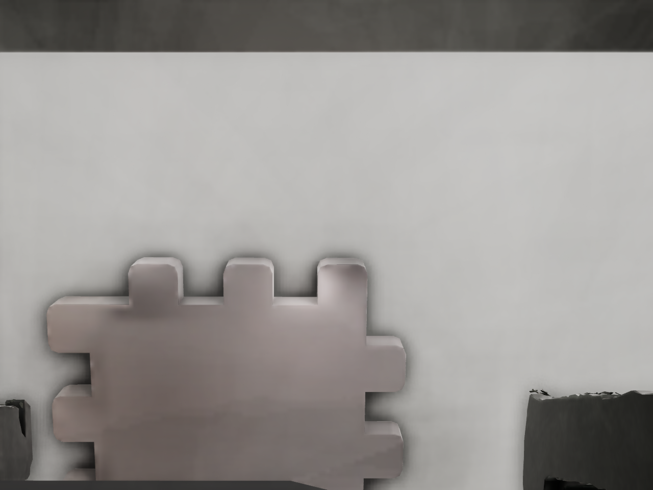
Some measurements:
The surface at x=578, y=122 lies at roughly 11 centimeters from the camera.
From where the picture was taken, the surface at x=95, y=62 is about 11 centimeters away.
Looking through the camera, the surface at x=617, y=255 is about 12 centimeters away.
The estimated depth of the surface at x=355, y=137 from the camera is 11 centimeters.
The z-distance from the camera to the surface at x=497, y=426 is 12 centimeters.
